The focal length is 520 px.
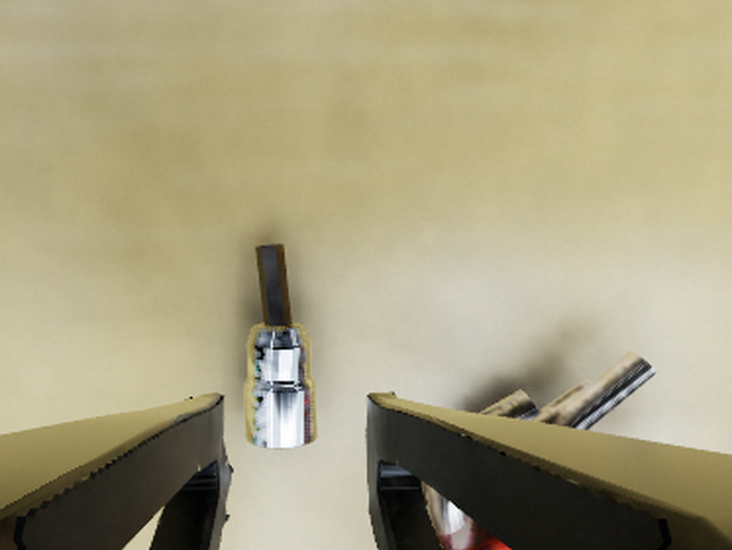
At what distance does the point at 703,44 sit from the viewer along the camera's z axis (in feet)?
0.403

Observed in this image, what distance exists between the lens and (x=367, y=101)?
4.46 inches

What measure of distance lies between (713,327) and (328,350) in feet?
0.293

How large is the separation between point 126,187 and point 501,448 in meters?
0.096

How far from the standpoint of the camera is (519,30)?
0.116 meters

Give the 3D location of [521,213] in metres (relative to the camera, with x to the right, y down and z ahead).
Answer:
(0.033, -0.013, 0.124)

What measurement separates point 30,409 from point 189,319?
0.149 feet

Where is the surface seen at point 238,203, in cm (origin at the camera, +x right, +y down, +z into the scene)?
(-2.9, -1.6, 11.3)

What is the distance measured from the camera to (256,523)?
129mm

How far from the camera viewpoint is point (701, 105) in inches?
4.93

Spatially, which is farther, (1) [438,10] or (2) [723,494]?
(1) [438,10]

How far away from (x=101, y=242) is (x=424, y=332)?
0.077 metres

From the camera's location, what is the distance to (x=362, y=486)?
0.131 m

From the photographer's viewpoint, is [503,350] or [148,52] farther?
[503,350]

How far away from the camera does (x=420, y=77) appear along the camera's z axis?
0.375ft

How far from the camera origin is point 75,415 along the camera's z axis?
0.116m

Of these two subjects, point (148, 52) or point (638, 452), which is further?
point (148, 52)

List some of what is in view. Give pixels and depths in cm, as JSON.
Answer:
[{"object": "silver socket", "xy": [287, 411], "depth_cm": 10.9}]
